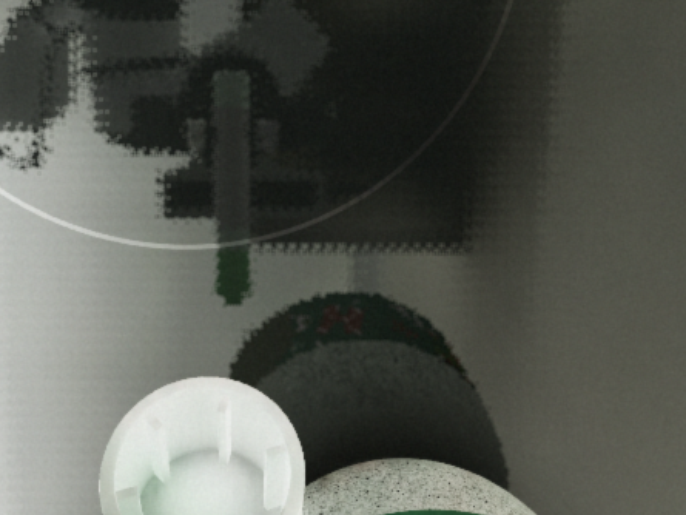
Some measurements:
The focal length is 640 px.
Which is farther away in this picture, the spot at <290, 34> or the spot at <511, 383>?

the spot at <511, 383>

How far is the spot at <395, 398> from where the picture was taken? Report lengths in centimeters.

24.3cm

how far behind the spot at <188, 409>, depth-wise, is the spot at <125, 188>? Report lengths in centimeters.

13.1cm

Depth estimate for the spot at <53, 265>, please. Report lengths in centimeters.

20.5cm

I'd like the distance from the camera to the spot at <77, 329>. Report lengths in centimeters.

21.4cm

